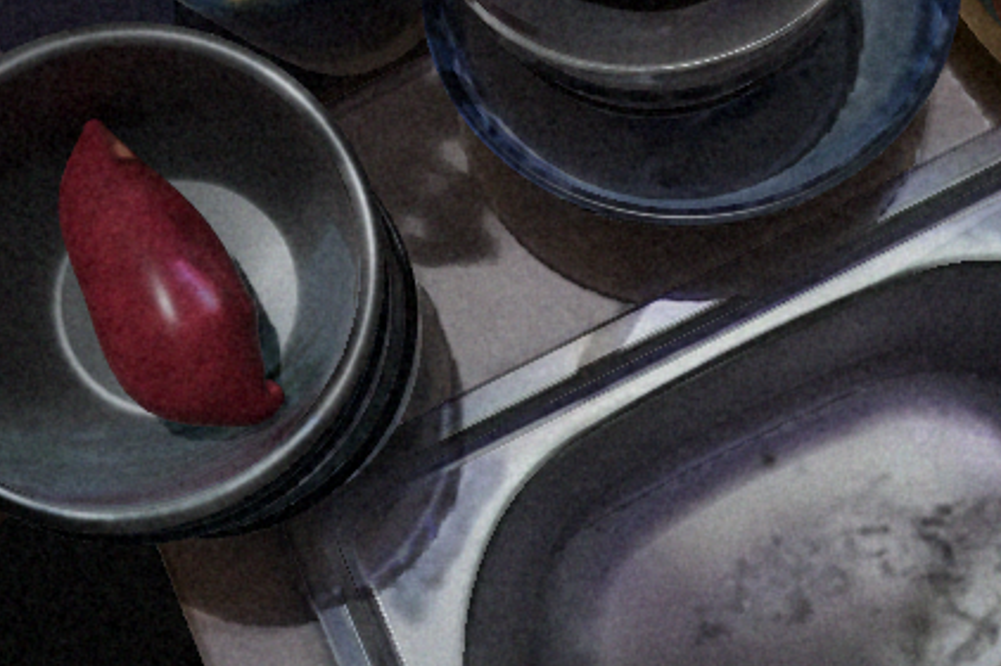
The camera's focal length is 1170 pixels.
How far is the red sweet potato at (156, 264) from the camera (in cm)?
35.2
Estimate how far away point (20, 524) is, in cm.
98.4
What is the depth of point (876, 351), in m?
0.567
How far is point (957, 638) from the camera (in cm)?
56.6
